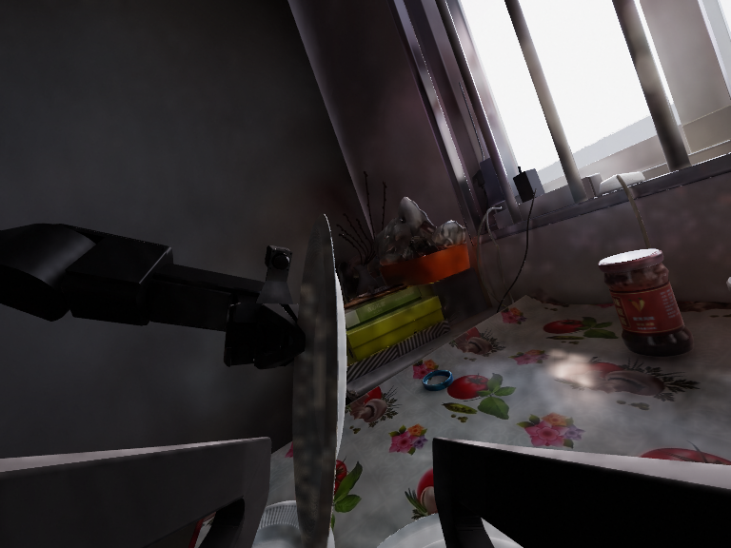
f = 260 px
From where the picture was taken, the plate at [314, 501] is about 0.127m away.
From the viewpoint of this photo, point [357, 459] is 0.360m away.
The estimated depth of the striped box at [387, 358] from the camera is 0.669m.
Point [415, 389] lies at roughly 0.487m from the camera.
